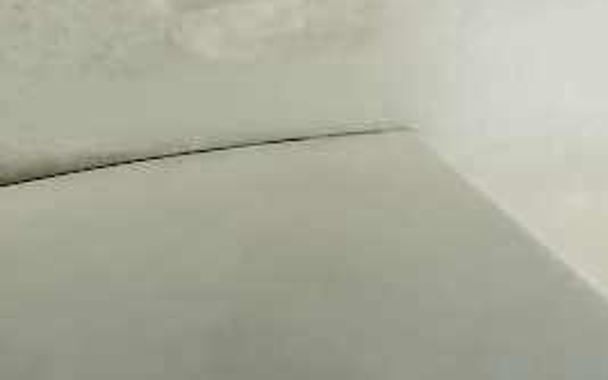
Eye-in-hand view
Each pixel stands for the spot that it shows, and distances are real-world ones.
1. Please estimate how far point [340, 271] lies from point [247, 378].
approx. 12.0 cm
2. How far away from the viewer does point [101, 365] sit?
approx. 29.3 cm
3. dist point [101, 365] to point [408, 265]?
approx. 13.2 cm
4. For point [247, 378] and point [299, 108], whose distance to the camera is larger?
point [299, 108]
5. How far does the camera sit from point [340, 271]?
approx. 38.0 cm
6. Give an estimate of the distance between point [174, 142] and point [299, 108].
approx. 12.1 cm
